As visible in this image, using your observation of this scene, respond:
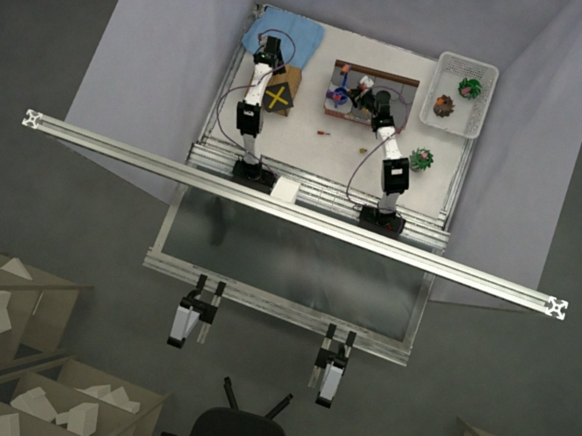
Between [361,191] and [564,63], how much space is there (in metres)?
0.908

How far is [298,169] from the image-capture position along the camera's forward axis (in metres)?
2.119

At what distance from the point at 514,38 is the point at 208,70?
4.229 ft

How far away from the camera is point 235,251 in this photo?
2050 mm

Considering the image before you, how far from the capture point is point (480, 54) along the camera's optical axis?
2055 millimetres

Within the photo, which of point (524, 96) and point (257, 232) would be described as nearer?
point (524, 96)

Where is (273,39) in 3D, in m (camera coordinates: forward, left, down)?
(1.773, 0.069, -0.689)

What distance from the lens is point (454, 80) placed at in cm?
212.0

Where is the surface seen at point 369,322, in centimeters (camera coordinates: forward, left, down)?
(197.5, -33.8, 44.8)

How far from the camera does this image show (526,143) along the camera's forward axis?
58.96 inches

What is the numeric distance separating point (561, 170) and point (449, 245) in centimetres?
81.9

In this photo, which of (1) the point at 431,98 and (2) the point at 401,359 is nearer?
(2) the point at 401,359

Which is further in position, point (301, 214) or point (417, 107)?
point (417, 107)

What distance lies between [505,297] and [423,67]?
4.719 ft

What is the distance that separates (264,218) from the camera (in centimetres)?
206.6

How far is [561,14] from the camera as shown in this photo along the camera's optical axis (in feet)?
5.323

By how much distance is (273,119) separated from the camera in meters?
2.136
